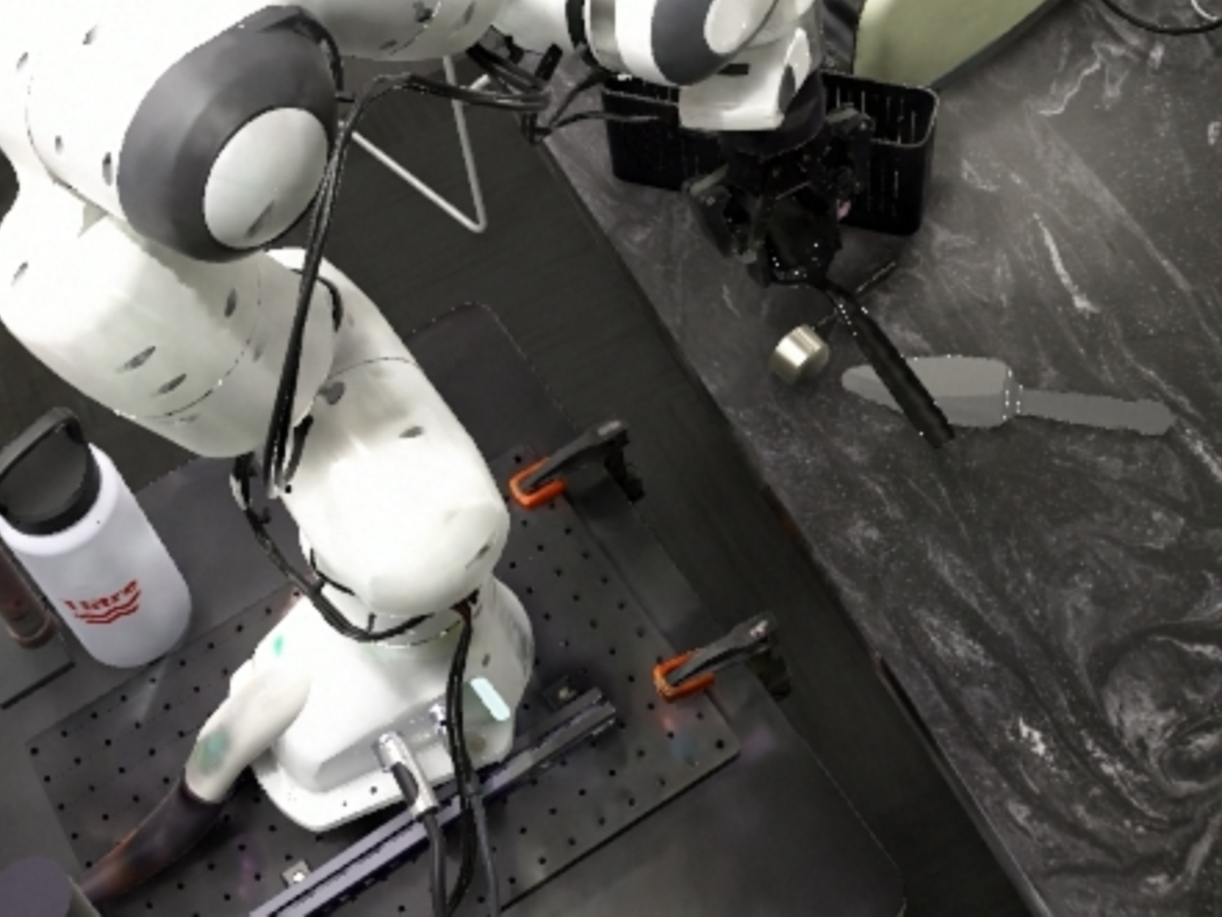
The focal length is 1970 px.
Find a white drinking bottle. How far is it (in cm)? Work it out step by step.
Location: (73, 483)
Opposite edges: (37, 584), (138, 505)
Span in the image = √((138 - 37)² + (584 - 505)²) = 128 px
Physical span ≈ 8.9 cm
Distance = focal length × physical span / span in the image = 1970 × 8.9 / 128 = 137.0 cm
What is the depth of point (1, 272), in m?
0.922
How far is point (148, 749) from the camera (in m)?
1.471
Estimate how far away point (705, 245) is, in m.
1.575
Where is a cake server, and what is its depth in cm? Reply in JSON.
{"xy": [985, 400], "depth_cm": 145.0}
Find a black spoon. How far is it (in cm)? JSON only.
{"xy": [785, 236], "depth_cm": 141.1}
